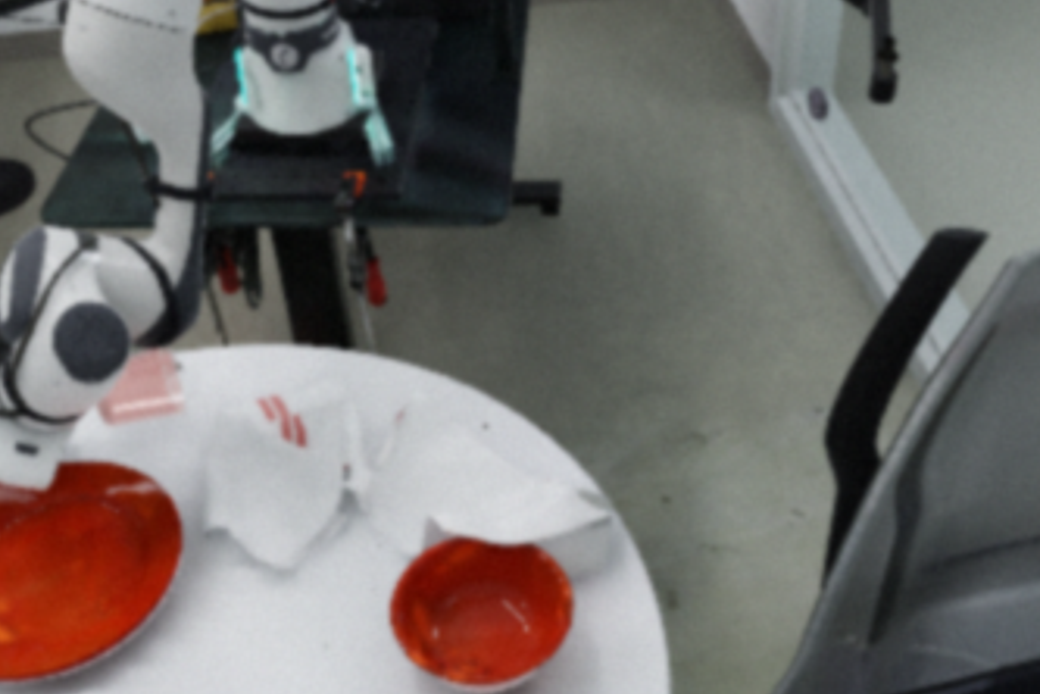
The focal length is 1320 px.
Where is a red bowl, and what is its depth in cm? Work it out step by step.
Location: (463, 586)
Edge pixels: (391, 606), (571, 625)
Size in pixels = √((571 - 391)² + (625 - 606)²) = 181 px
Actual size ≈ 16.4 cm
Depth = focal length · actual size / size in pixels = 1320 · 16.4 / 181 = 119.6 cm
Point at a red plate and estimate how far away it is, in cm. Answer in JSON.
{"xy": [23, 608], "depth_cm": 126.9}
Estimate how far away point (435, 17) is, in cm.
202.4
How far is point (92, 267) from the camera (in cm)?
120.9
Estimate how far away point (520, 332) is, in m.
2.672
